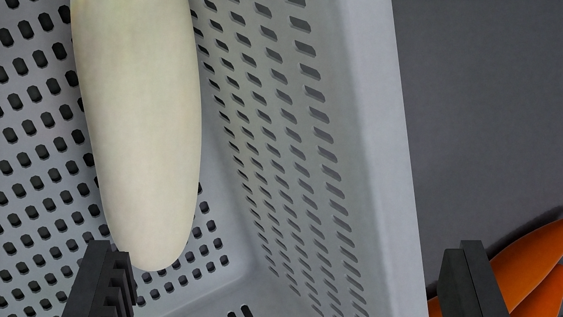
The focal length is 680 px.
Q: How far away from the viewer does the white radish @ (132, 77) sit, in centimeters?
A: ~21.8 centimeters
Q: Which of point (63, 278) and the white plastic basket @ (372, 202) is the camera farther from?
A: Point (63, 278)
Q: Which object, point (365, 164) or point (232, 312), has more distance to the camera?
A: Point (232, 312)
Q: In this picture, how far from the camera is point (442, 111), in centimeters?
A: ~34.6 centimeters
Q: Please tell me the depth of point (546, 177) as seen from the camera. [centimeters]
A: ~41.2 centimeters
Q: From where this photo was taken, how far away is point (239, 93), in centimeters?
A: ~23.9 centimeters
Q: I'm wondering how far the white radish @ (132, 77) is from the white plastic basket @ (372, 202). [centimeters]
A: ~8.6 centimeters
